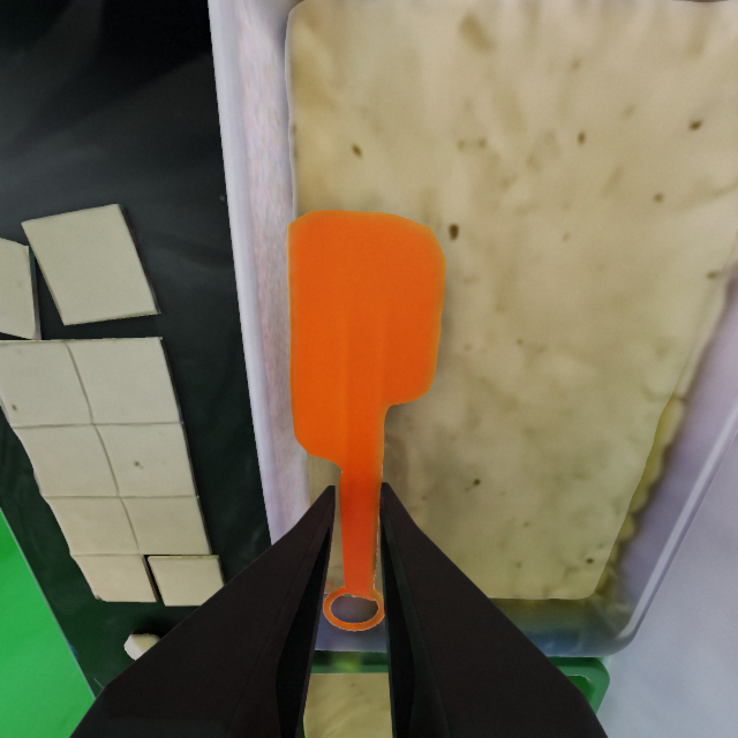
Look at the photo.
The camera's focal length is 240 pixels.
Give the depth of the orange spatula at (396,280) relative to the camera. 7.7cm
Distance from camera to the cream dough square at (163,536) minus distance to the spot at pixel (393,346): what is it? 8.7cm
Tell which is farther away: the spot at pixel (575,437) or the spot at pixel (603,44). the spot at pixel (575,437)
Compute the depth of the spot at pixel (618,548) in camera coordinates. 14.0cm
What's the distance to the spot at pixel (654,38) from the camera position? 8.1cm
